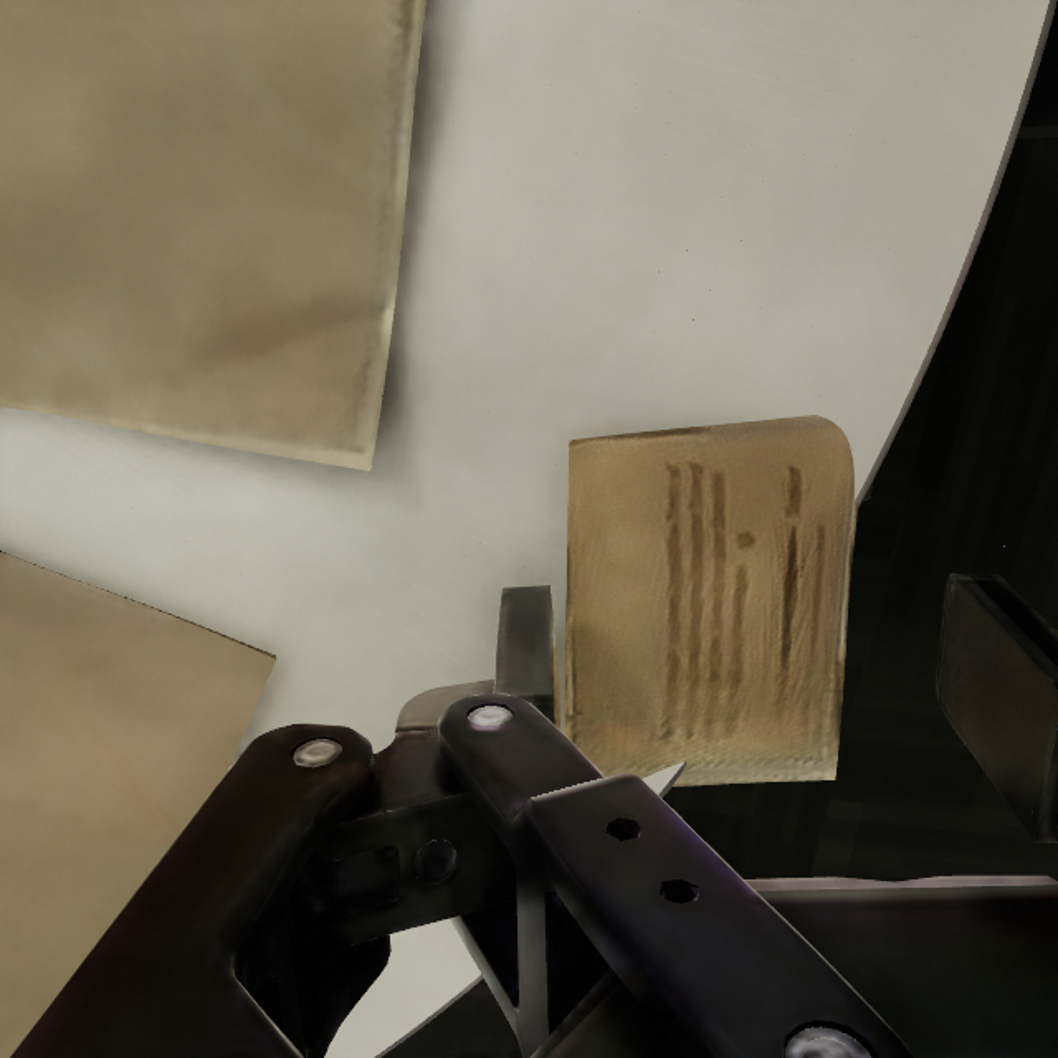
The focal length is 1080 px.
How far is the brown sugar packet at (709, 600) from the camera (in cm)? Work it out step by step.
Real span ≈ 4.7 cm
Endpoints: (565, 600), (848, 600)
Span in pixels = 848 - 565 = 283 px
Distance from the camera = focal length * real span / span in pixels = 1080 * 4.7 / 283 = 17.9 cm
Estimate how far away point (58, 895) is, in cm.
19.4
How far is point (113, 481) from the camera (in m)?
0.173
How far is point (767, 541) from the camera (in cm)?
17.3
